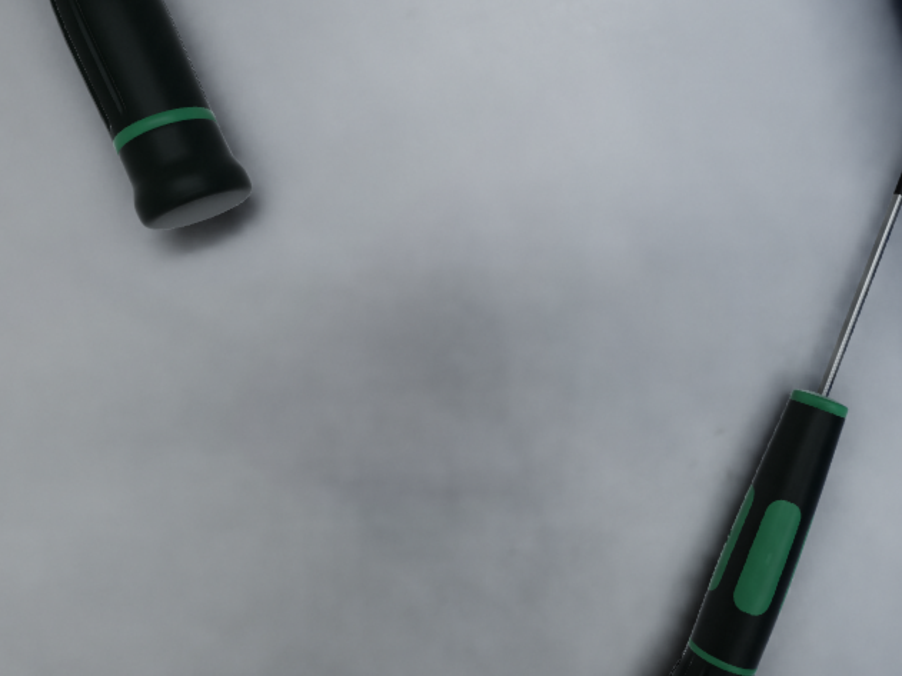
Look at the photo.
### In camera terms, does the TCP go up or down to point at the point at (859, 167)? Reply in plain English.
To line up on the point at (859, 167), the camera view shows the gripper should go up.

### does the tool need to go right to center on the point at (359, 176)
No

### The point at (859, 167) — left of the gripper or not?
No

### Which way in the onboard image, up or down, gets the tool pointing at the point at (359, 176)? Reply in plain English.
Judging by the wrist camera, the tool tip reaches alignment with the point at (359, 176) by moving up.

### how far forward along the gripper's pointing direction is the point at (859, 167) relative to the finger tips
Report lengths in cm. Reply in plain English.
The forward offset of the point at (859, 167) from the gripper's fingertips along the approach axis is 7.4 centimeters.

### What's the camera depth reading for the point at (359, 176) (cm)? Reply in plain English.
Measured from the camera, the point at (359, 176) is 14.7 centimeters away.

